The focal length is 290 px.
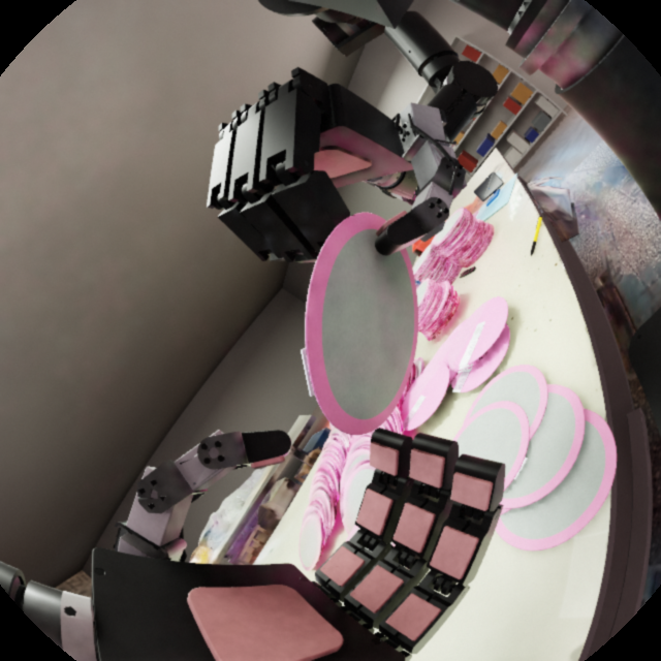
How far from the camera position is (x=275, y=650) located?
65 millimetres

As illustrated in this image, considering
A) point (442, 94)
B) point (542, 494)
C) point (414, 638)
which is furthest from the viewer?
point (442, 94)

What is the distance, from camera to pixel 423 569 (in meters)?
0.139

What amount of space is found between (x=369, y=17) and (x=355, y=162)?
302 millimetres

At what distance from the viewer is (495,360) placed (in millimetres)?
435

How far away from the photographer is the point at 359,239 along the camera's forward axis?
0.183 metres

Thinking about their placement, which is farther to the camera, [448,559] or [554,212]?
[554,212]

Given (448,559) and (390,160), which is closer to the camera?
(448,559)

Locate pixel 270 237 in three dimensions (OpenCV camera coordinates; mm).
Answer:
(-43, -67, 195)

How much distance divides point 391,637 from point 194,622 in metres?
0.114

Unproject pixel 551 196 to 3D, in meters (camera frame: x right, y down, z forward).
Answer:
(0.804, -0.488, 0.750)

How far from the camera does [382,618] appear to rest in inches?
4.53

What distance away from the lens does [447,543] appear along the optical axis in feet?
0.409

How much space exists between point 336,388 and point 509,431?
0.277 meters

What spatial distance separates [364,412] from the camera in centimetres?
20.1

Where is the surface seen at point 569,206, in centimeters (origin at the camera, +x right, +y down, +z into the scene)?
(81.4, -42.4, 67.3)

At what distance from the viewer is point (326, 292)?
159mm

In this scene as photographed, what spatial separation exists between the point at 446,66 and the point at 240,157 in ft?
1.799

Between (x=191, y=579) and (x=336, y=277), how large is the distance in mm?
191

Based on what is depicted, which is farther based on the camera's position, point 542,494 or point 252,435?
point 542,494

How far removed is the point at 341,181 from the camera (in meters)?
0.287

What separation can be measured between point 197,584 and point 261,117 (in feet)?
0.912

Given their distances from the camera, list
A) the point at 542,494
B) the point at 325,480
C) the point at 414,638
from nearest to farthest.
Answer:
the point at 414,638, the point at 542,494, the point at 325,480
